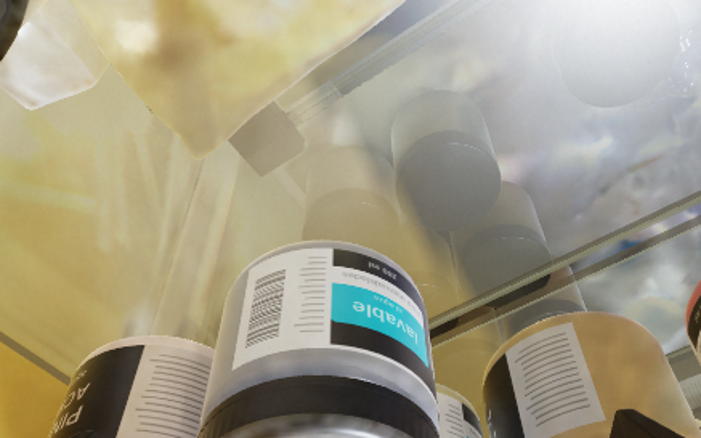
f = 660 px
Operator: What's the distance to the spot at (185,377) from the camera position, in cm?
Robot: 21.8 centimeters
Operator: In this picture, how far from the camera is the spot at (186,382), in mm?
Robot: 217 millimeters
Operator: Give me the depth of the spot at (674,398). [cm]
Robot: 19.7 centimeters
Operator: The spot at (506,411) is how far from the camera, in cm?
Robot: 21.3 centimeters
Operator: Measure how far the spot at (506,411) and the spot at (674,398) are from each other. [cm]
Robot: 5.3 centimeters
